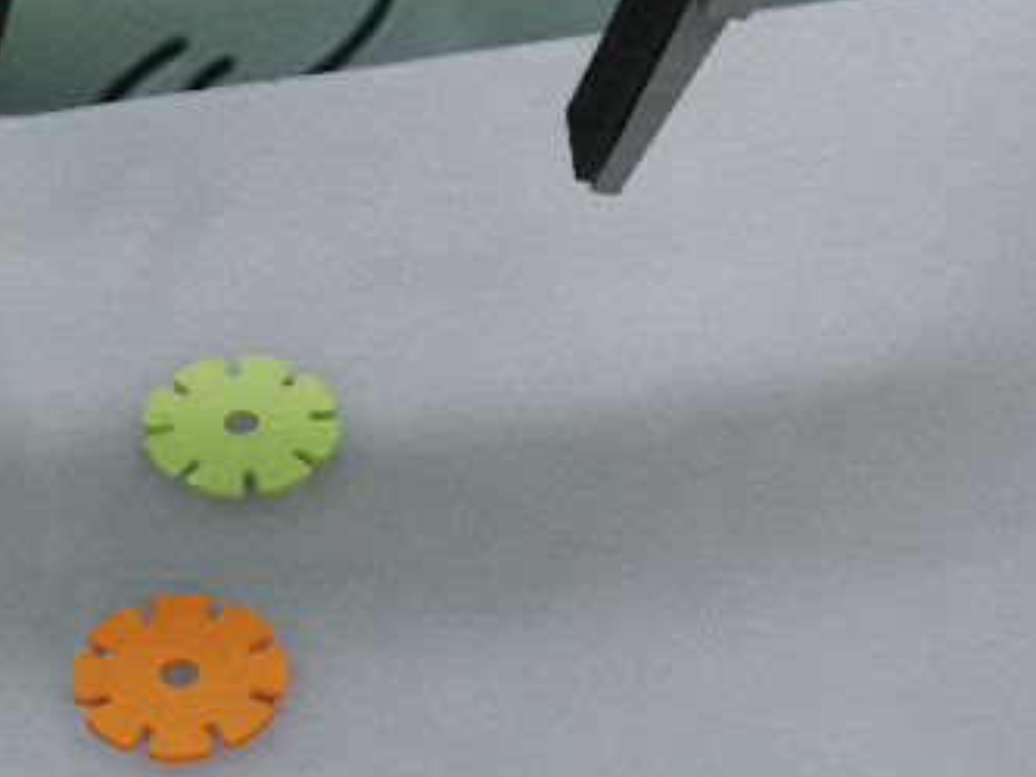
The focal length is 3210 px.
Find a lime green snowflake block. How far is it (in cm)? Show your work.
Location: (200, 436)
Endpoints: (143, 425), (339, 425)
Apparent span = 339 - 143 = 196 px
Physical span ≈ 3.2 cm
Depth = focal length * physical span / apparent span = 3210 * 3.2 / 196 = 52.4 cm
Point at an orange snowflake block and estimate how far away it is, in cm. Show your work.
Location: (210, 703)
Endpoints: (72, 677), (285, 677)
Apparent span = 285 - 72 = 213 px
Physical span ≈ 3.2 cm
Depth = focal length * physical span / apparent span = 3210 * 3.2 / 213 = 48.2 cm
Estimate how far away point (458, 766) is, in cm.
48.2
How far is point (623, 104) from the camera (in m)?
0.43
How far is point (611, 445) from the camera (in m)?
0.54
